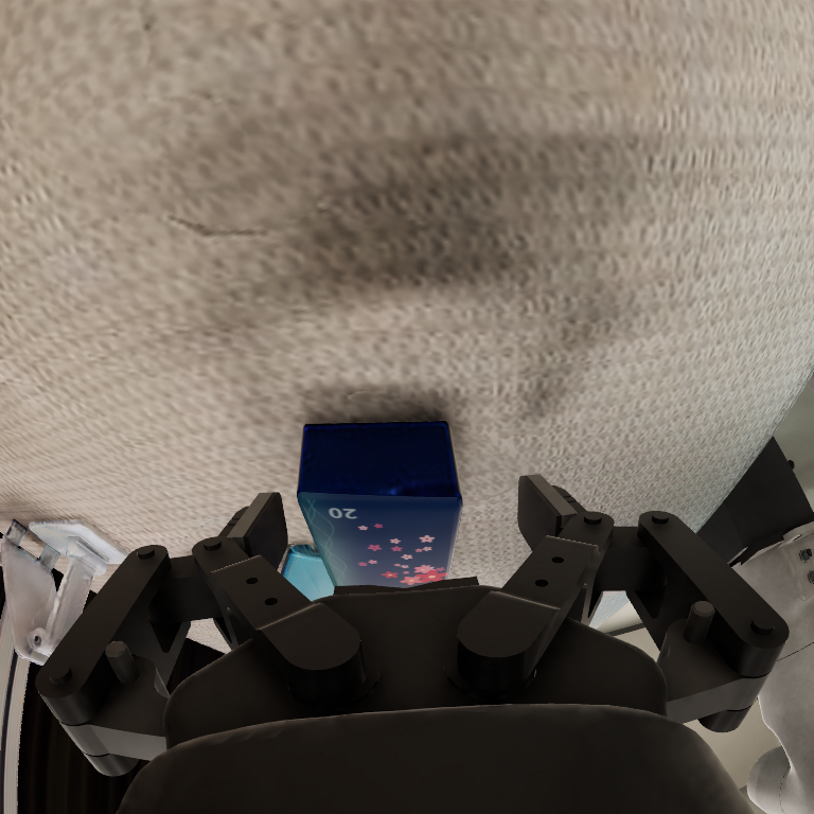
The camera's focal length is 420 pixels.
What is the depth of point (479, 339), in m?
0.128
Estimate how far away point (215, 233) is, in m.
0.095
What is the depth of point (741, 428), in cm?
17.5
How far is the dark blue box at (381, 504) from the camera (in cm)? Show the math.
Physical span ≈ 5.3 cm
Endpoints: (300, 506), (463, 503)
Span in pixels = √((463 - 300)² + (506 - 503)²) = 163 px
Distance = focal length · physical span / span in pixels = 420 · 5.3 / 163 = 13.7 cm
